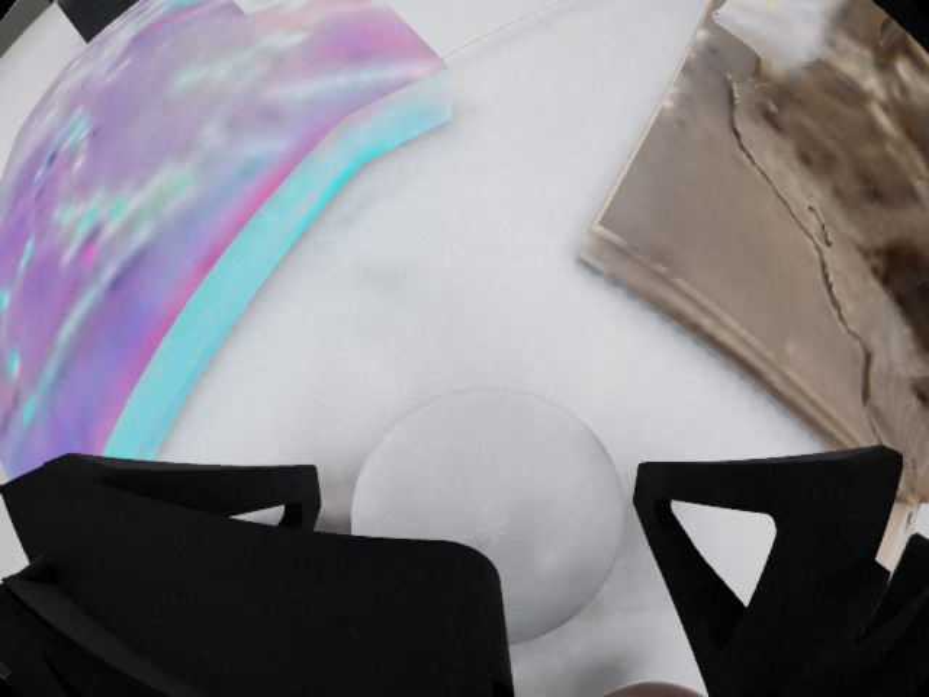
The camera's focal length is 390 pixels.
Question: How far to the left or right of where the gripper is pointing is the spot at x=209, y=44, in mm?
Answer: That's 157 mm left.

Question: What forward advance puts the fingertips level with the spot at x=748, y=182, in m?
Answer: I'd say 0.034 m.

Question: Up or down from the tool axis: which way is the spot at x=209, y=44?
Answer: The gripper should go up.

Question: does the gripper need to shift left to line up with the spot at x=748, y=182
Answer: no

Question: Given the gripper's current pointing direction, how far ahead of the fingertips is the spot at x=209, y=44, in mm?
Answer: Roughly 64 mm ahead of the tips.

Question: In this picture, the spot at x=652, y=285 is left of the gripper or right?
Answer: The answer is right.

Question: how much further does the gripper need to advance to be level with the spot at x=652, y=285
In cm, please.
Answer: Something like 2.7 cm.

